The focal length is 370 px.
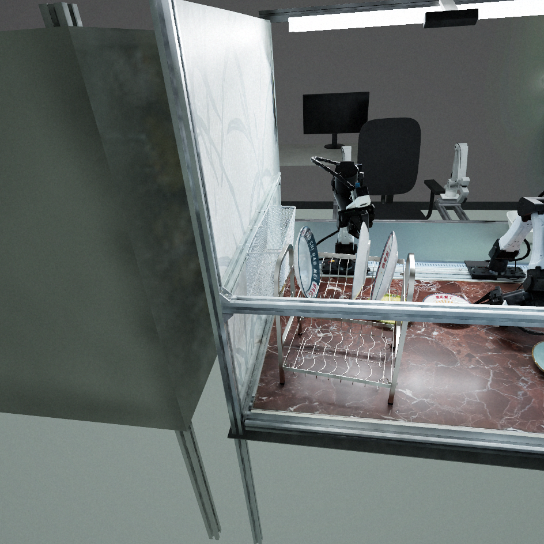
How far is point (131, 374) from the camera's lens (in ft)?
3.20

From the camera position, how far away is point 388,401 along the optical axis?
3.325 ft

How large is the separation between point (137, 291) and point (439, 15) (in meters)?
1.28

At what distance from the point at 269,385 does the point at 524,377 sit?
74.0 cm

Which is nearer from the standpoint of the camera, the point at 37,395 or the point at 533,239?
the point at 37,395

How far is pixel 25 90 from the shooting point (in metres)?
0.63

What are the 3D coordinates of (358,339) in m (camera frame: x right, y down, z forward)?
(0.291, 0.227, 1.250)

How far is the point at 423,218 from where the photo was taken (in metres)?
2.71

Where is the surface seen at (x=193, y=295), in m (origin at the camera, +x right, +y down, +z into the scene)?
(-0.229, 0.068, 1.089)

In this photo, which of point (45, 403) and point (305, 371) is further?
point (45, 403)

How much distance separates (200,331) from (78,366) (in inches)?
13.45

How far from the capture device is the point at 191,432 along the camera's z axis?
1130mm

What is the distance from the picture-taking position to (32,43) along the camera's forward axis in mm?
587

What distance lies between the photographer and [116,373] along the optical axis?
0.98 m

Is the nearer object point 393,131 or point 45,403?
point 45,403

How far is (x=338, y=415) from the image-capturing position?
997 millimetres

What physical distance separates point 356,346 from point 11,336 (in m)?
0.99
